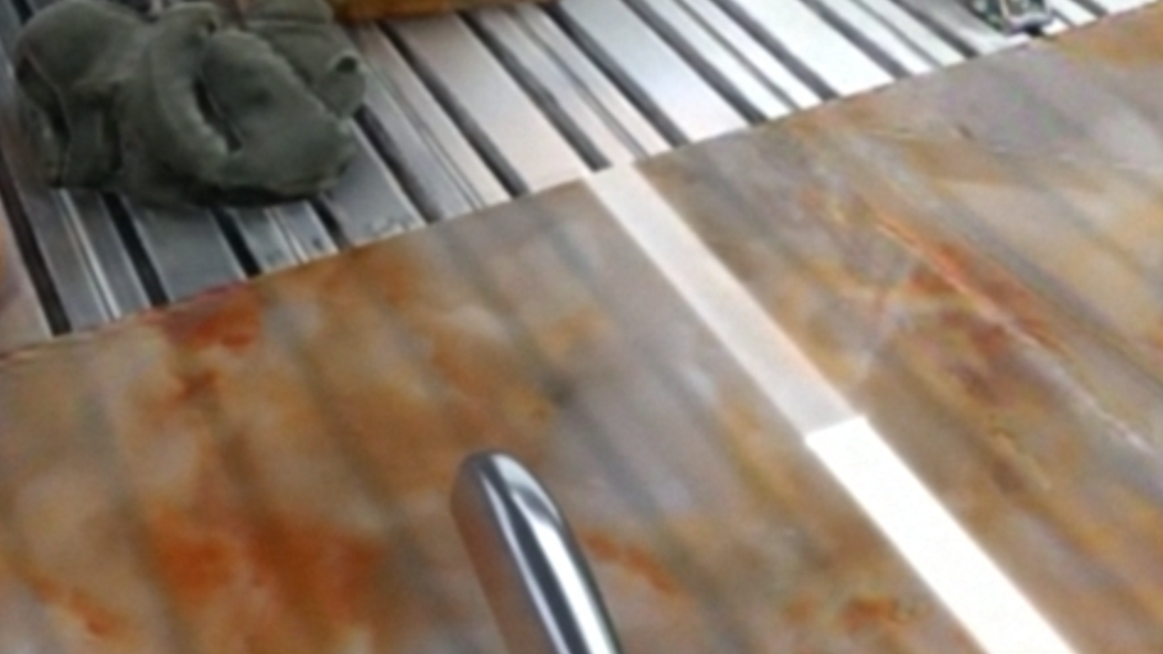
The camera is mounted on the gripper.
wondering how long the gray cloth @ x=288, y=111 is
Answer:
roughly 14.9 centimetres
